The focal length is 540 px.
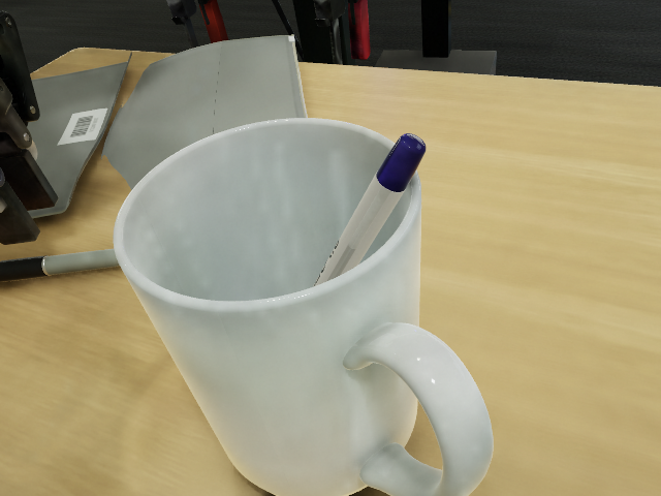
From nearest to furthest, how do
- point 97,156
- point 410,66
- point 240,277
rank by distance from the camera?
point 240,277
point 97,156
point 410,66

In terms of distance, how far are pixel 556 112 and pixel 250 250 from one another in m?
0.292

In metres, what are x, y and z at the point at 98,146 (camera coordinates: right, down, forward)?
(-0.194, -0.085, 0.455)

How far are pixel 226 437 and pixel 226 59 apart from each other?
1.410 ft

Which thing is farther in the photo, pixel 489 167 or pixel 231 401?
pixel 489 167

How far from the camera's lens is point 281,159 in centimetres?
20.1

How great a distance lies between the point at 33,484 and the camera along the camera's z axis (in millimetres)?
234

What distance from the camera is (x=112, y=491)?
227 millimetres

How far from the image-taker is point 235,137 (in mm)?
192

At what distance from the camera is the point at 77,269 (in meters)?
0.329

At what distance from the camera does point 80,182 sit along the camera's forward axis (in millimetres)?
415

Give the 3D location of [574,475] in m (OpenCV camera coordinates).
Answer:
(0.094, 0.087, 0.209)

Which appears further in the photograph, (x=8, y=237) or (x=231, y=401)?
(x=8, y=237)

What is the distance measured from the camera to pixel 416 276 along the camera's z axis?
161mm

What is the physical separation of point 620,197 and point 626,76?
1775 mm

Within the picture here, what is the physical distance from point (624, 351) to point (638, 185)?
0.133 metres

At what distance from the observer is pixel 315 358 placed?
0.468ft
